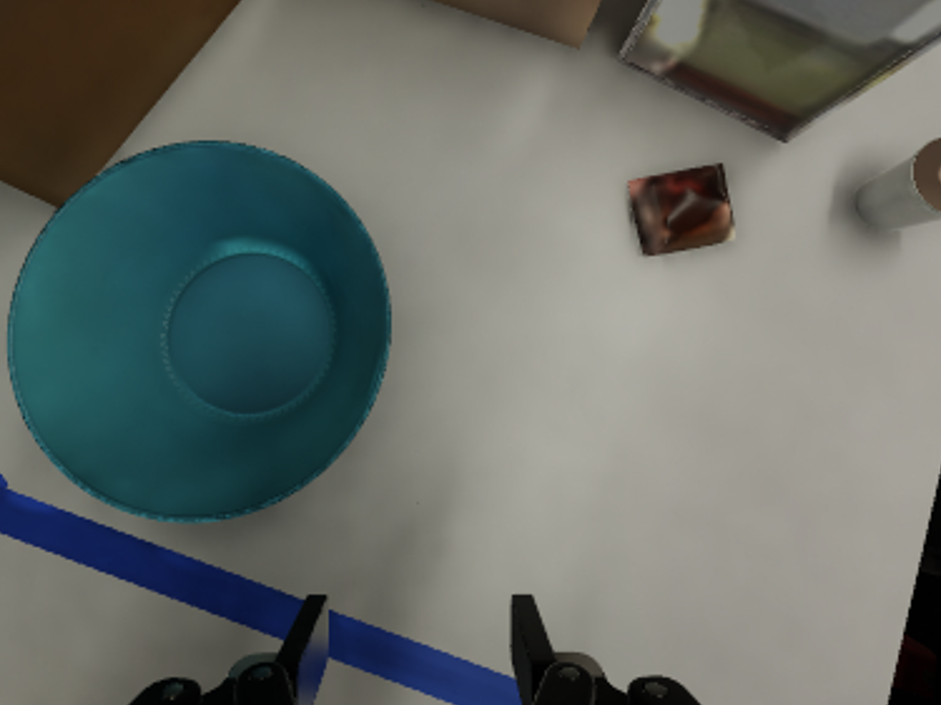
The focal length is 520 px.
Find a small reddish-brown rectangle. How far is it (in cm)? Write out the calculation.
Position in the image: (661, 209)
Edges: (674, 170), (690, 250)
Size in the image = √((690 - 674)² + (250 - 170)²) = 82 px
Actual size ≈ 4.6 cm
Depth = focal length × actual size / size in the image = 520 × 4.6 / 82 = 29.2 cm
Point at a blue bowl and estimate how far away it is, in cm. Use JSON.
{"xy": [179, 377], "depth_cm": 30.2}
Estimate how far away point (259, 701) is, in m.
0.117
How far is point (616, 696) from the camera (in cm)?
12.6
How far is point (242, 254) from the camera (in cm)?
30.9
